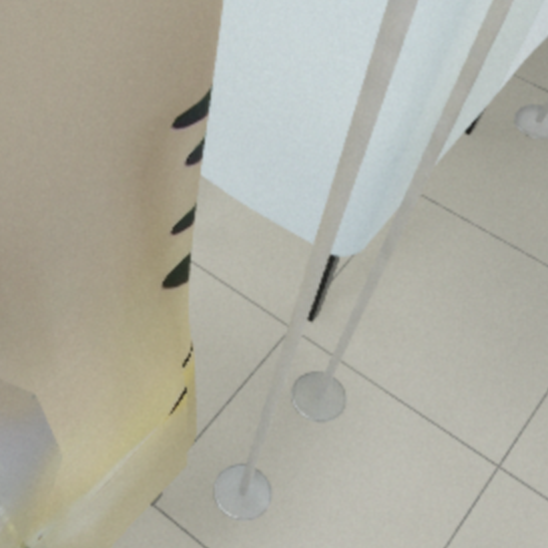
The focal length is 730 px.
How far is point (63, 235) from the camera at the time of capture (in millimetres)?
529

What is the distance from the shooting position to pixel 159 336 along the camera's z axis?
33.65 inches

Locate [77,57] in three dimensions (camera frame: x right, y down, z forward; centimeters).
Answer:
(-11.8, -12.7, 43.0)

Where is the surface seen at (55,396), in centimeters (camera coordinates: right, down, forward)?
(-21.5, 11.9, 67.5)

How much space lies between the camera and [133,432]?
0.935 metres

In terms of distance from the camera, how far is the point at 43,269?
1.741 ft

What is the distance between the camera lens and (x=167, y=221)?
27.47 inches

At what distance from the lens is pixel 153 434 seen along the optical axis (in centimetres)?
100.8

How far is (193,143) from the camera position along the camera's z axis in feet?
2.122

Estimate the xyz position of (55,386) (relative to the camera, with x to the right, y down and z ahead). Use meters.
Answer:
(-0.211, 0.108, 0.663)

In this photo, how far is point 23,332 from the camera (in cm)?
55.9

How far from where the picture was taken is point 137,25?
0.470 metres
